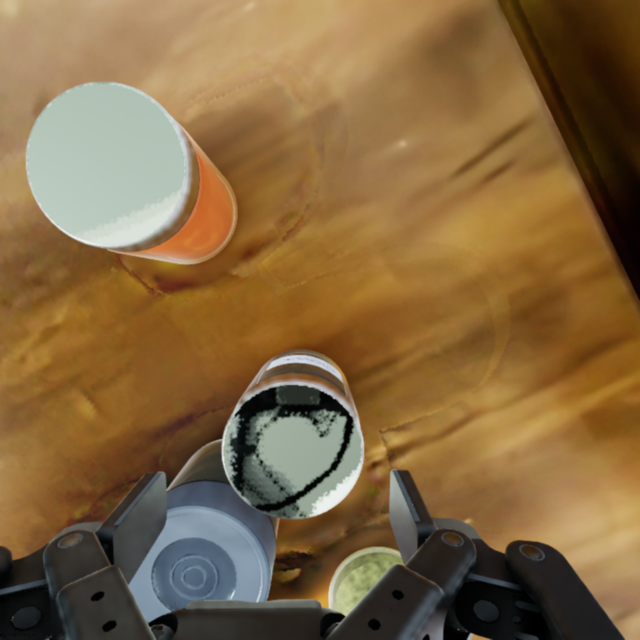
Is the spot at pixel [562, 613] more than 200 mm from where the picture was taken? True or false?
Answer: false
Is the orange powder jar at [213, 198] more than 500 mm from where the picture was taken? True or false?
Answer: false
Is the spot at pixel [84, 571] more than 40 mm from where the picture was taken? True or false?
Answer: true
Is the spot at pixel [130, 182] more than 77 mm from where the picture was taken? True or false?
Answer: true
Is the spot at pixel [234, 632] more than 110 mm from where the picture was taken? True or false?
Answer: false
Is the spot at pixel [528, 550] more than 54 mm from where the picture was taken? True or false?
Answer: true
